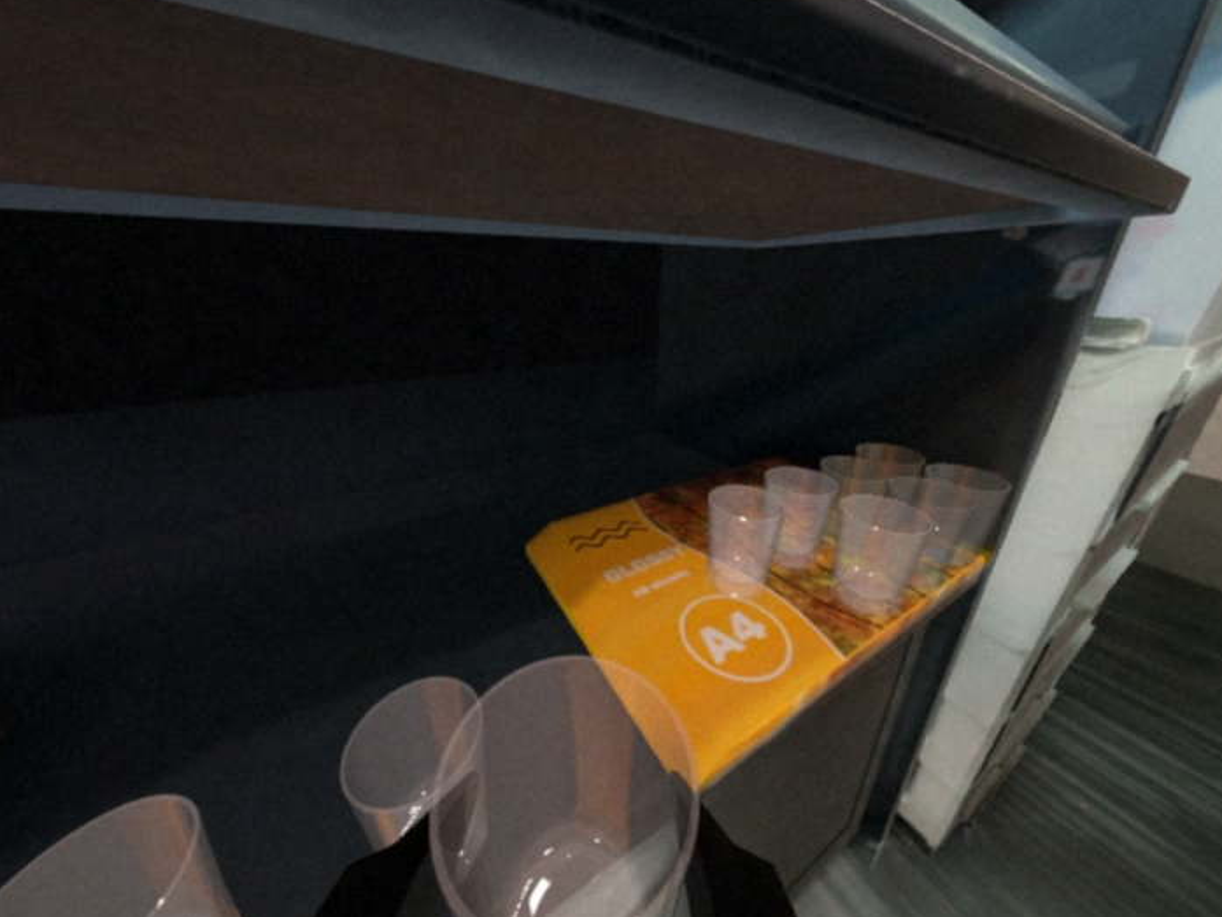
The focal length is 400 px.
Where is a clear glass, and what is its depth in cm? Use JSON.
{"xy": [530, 875], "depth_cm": 10.7}
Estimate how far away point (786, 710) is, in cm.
21.6
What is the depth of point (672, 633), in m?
0.26
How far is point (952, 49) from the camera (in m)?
0.10
